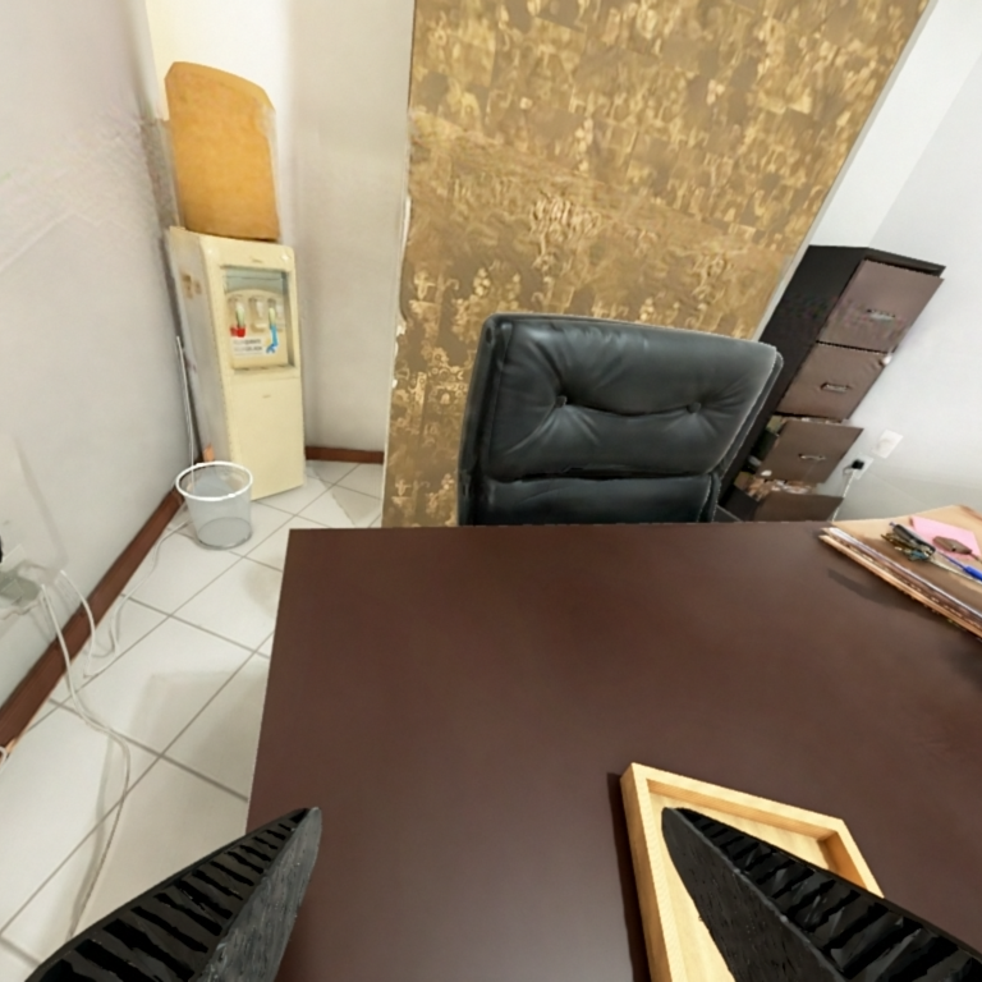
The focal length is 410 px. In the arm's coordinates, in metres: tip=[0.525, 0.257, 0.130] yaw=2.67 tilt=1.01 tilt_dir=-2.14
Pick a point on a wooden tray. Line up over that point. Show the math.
Wooden tray: at (685, 785)
Where the gripper would land: (413, 957)
Gap right in the picture ~ 0.188 m
Gap up in the picture ~ 0.086 m
Picture right, in the arm's axes = (cos(yaw), sin(yaw)) = (cos(2.67), sin(2.67)) = (-0.891, 0.454)
Picture up, in the arm's axes = (-sin(yaw), cos(yaw)) = (-0.454, -0.891)
Move = gap right * picture right + gap up * picture up = 0.188 * (-0.891, 0.454) + 0.086 * (-0.454, -0.891) = (-0.207, 0.009) m
Goal = tip + move = (0.525, 0.257) + (-0.207, 0.009) = (0.318, 0.266) m
Length of the move = sqrt((-0.207)**2 + 0.009**2) = 0.207 m
Already lined up (within 0.02 m)? 0.207 >= 0.02, so no
